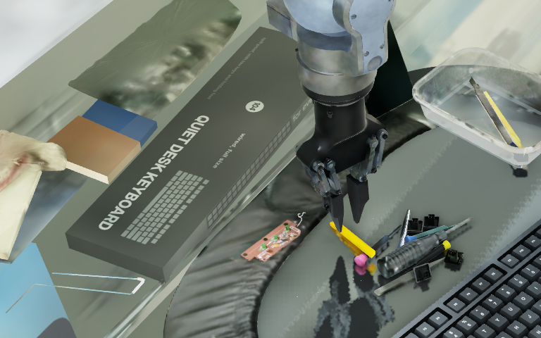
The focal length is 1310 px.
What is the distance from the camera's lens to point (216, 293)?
4.358 ft

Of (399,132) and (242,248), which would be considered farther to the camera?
(399,132)

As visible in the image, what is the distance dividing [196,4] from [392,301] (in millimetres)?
649

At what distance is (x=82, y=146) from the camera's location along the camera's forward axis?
157.9 centimetres

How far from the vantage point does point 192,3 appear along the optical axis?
70.94 inches

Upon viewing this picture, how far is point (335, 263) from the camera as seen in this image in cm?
135.3

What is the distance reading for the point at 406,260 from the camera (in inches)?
52.17

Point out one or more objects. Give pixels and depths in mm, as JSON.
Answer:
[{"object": "yellow capped mini screwdriver", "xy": [430, 254], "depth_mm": 1341}, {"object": "red brown circuit board", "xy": [270, 242], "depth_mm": 1372}]

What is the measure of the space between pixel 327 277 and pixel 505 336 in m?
0.199

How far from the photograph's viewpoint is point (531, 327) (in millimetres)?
1245

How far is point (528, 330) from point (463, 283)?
81 millimetres

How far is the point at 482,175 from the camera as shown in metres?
1.435

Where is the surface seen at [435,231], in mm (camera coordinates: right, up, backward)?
(172, -65, -1365)

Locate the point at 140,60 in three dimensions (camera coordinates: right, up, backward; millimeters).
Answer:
(-170, 142, -1711)

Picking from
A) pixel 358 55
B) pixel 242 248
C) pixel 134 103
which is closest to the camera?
pixel 358 55

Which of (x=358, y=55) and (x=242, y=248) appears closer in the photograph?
(x=358, y=55)

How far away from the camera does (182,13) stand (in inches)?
70.21

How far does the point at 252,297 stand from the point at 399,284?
0.488 ft
